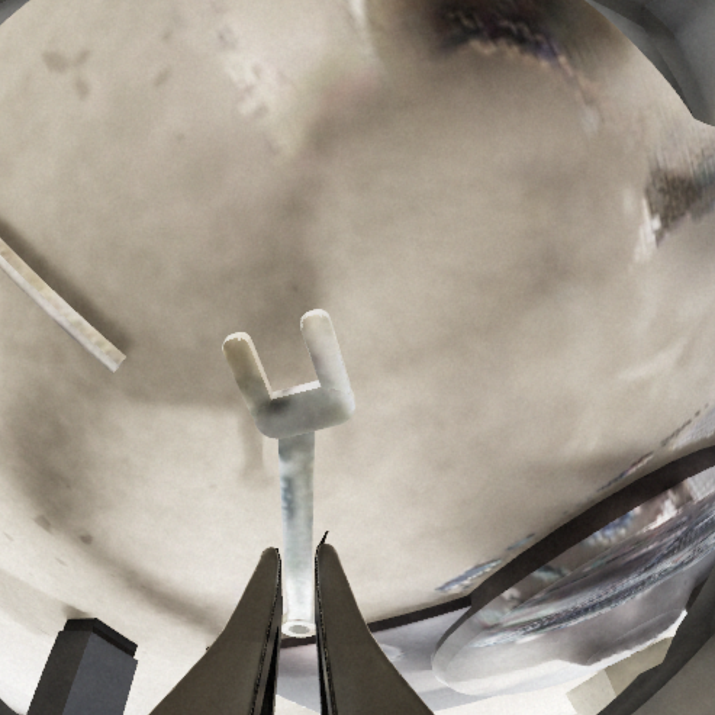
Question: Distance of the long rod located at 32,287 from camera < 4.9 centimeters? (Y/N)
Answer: N

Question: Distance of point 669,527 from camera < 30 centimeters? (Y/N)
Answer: Y

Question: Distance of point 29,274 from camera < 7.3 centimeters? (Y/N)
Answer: N

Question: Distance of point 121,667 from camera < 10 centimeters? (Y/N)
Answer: N

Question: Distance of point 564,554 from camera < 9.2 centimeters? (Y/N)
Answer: N

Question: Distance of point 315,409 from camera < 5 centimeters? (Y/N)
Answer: N

